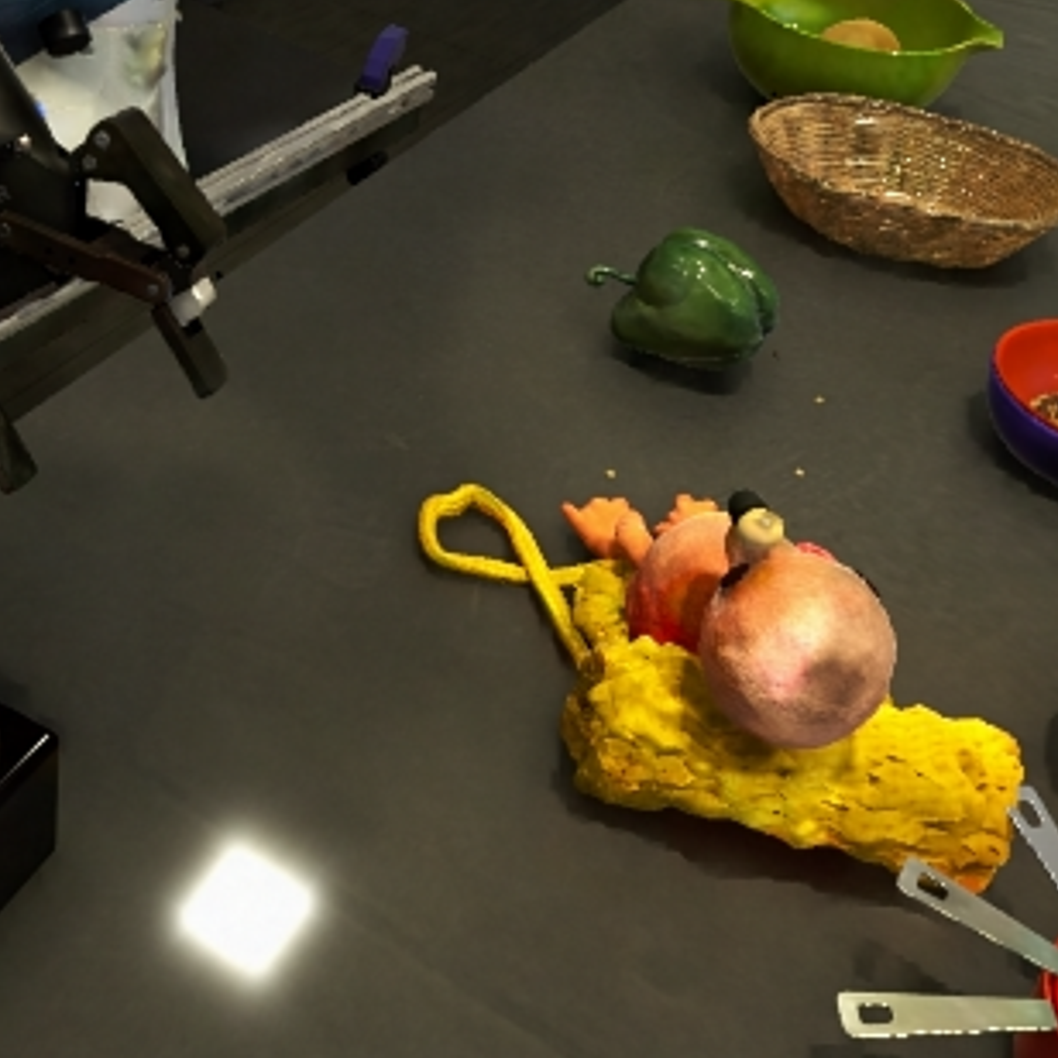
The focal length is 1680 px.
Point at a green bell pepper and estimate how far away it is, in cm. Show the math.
Position in the image: (688, 300)
Opposite edges: (615, 339), (764, 271)
Span in pixels = sqrt((764 - 615)^2 + (339 - 271)^2) = 164 px
Actual span: about 9.6 cm
Depth = focal length * actual span / span in pixels = 1680 * 9.6 / 164 = 98.3 cm
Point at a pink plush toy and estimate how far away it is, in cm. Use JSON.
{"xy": [788, 626], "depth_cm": 66.6}
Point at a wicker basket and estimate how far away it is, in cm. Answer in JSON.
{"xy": [894, 166], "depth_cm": 123.6}
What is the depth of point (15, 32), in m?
0.660
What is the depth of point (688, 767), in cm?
71.5
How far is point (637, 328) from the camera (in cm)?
101.0
